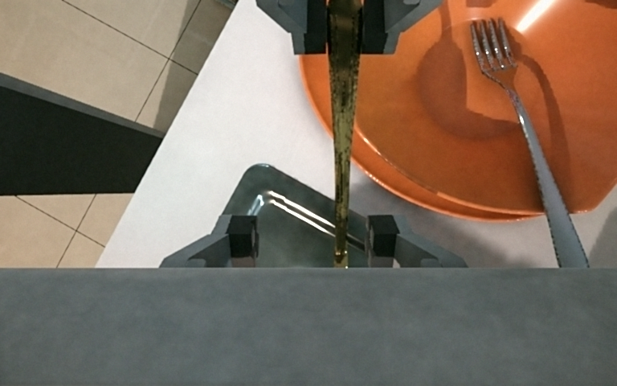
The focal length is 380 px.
[INFO] the metal fork at pixel x=565, y=246 distance from lens: 22.1 cm
[INFO] which farther the surface at x=560, y=231 vs the metal spoon at pixel x=345, y=84: the surface at x=560, y=231
[INFO] range to the surface at x=525, y=84: 28.5 cm
[INFO] distance from camera to the surface at x=44, y=2: 116.0 cm
[INFO] dist the metal fork at pixel x=565, y=246 to the metal spoon at pixel x=345, y=84: 16.5 cm
